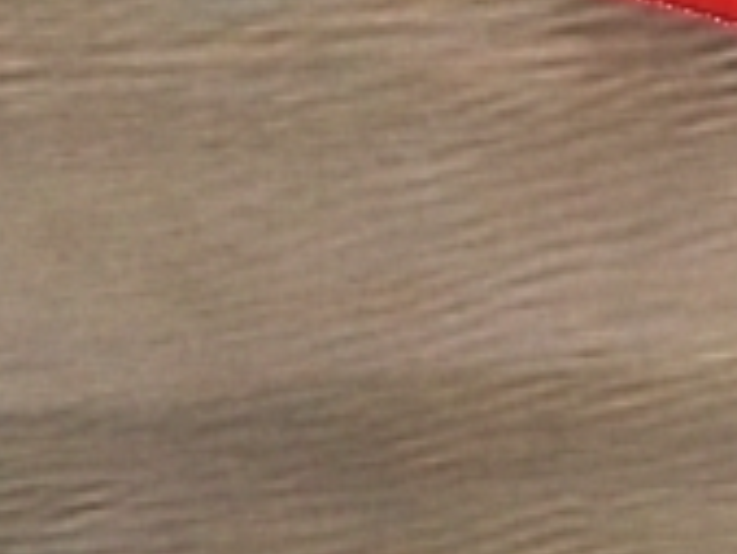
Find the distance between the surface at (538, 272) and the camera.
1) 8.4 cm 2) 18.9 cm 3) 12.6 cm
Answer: 2) 18.9 cm
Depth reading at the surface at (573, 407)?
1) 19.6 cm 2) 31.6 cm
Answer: 1) 19.6 cm
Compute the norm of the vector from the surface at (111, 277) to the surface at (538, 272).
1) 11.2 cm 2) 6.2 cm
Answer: 2) 6.2 cm
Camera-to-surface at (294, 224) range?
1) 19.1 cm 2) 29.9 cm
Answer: 1) 19.1 cm
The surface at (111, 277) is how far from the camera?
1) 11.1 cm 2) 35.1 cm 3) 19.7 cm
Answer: 3) 19.7 cm
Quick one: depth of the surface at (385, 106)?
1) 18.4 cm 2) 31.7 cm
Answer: 1) 18.4 cm
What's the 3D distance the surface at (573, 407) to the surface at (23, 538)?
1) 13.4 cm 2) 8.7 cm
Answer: 2) 8.7 cm
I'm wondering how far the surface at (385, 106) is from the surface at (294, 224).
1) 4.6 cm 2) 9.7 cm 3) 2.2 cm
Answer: 3) 2.2 cm
